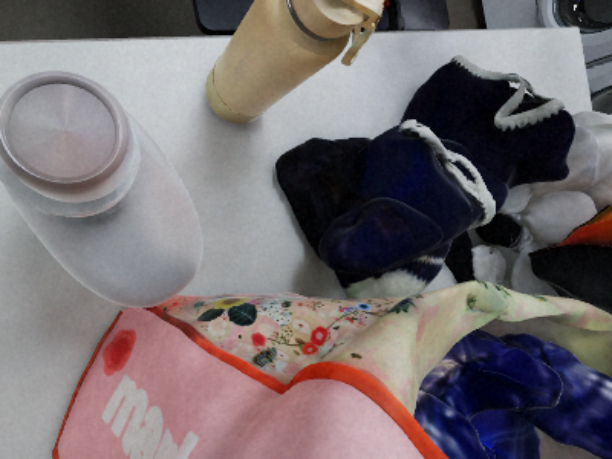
- If I'm looking through this camera, how far away is the spot at pixel 435,421 in metres?
- 0.247 m.
- If I'm looking through this camera, how far away is the beige water bottle at pixel 259,77 in metres?
- 0.301 m.
- If I'm looking through this camera, how far away is the spot at pixel 156,393 in metres?
- 0.277 m.
- If I'm looking through this camera, how far away is the spot at pixel 603,242 in metres?
- 0.594 m.
- If I'm looking through this camera, how far away is the spot at pixel 234,227 in metres?
- 0.435 m.
- If I'm looking through this camera, how far away is the navy garment at pixel 412,199 in metres?
- 0.445 m.
- What depth does the camera see the black cloth at pixel 312,204 at in metres?
- 0.469 m.
- Is the spot at pixel 31,86 or the spot at pixel 565,335 the nearer one?
- The spot at pixel 31,86.
